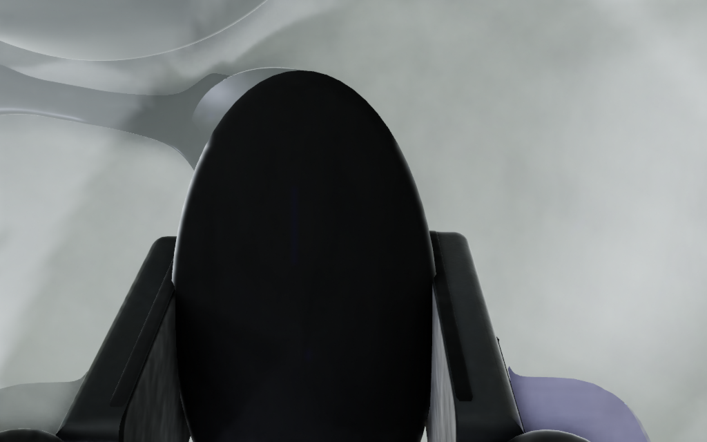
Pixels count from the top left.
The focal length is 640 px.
What's the camera depth reading for pixel <440, 390>?
72 millimeters

Guess how far pixel <180, 369> is from the lens.
80 millimeters

From where this photo was taken, how far away is pixel <235, 290>?
77 millimeters

How far away from the viewer does pixel <282, 336> sit?
77 millimeters

Find the depth of pixel <371, 126>.
77 millimeters

How far is pixel <552, 413> from where the picture was taken?
65 millimeters

